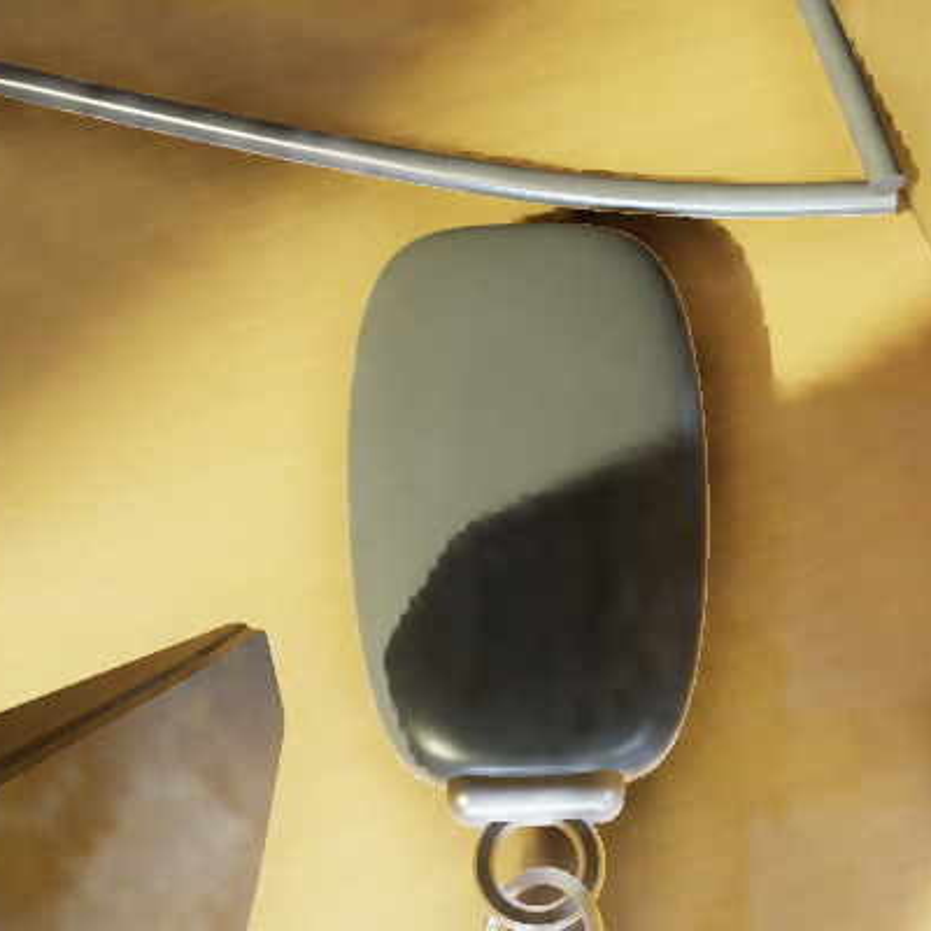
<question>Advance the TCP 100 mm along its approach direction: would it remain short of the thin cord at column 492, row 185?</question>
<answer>No.</answer>
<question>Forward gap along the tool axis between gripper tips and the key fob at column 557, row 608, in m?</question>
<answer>0.014 m.</answer>
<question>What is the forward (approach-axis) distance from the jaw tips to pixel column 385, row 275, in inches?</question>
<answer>1.8 in.</answer>
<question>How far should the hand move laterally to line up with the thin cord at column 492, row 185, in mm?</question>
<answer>Left by 13 mm.</answer>
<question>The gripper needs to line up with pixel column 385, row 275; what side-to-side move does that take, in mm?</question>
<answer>Left by 22 mm.</answer>
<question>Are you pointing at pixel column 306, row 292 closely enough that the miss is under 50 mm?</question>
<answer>Yes.</answer>
